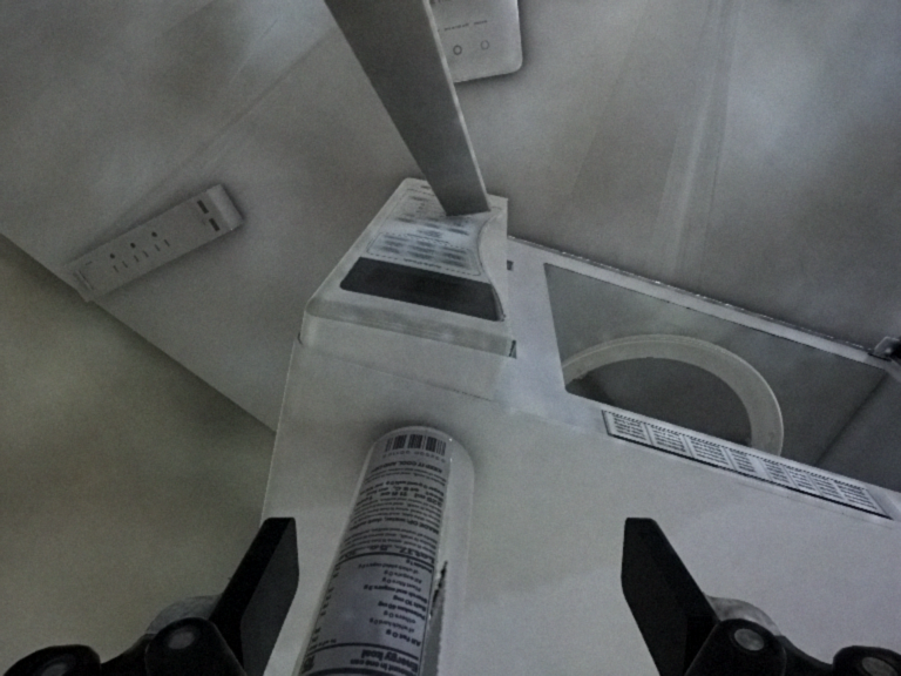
Relative distance to fingertips: is the surface at column 351, row 443 or the silver can @ column 383, row 593 closer?
A. the surface at column 351, row 443 B. the silver can @ column 383, row 593

B

Give me the in-plane correction for aiming the gripper at the white desk lamp @ column 400, row 72.
A. left 2.3 centimeters; up 14.0 centimeters B. right 2.3 centimeters; up 14.0 centimeters C. left 2.3 centimeters; down 14.0 centimeters D. right 2.3 centimeters; down 14.0 centimeters

A

you're the gripper. is the surface at column 534, row 58 less than 29 centimeters from your fingertips?
A. No B. Yes

A

How far apart are the fingertips and the surface at column 368, row 166?
A. 44.0 centimeters B. 30.1 centimeters

A

How far must I push the gripper forward so the fingertips line up with the white desk lamp @ column 400, row 72?
A. 11.2 centimeters B. 3.5 centimeters C. 6.2 centimeters

A

